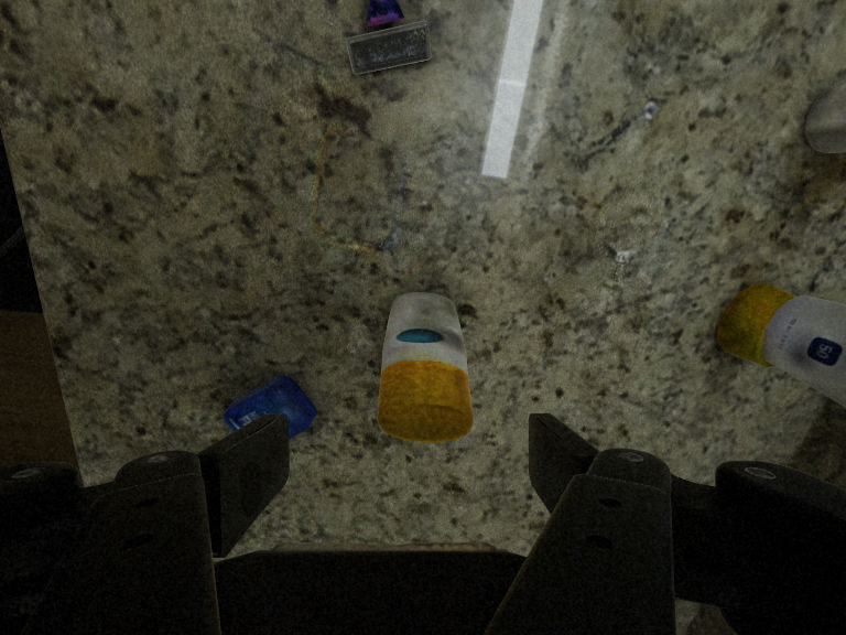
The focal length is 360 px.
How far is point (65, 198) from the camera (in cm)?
20.9
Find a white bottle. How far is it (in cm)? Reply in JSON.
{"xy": [404, 340], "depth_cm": 16.4}
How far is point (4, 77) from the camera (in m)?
0.188
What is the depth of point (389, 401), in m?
0.124
